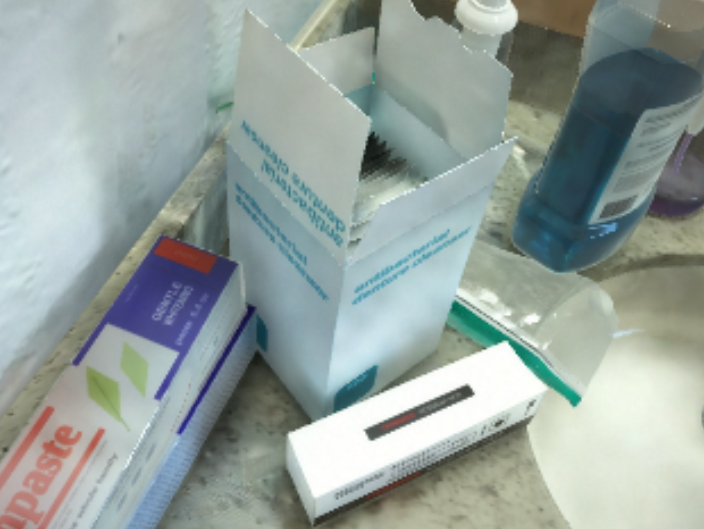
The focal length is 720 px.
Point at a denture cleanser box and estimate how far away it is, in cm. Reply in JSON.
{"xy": [305, 330], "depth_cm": 39.7}
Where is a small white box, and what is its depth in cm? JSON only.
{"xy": [341, 441], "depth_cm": 40.1}
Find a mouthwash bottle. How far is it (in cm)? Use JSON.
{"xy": [587, 173], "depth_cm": 48.0}
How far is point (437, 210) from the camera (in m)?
0.35
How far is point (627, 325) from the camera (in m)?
0.66
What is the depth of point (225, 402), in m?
0.45
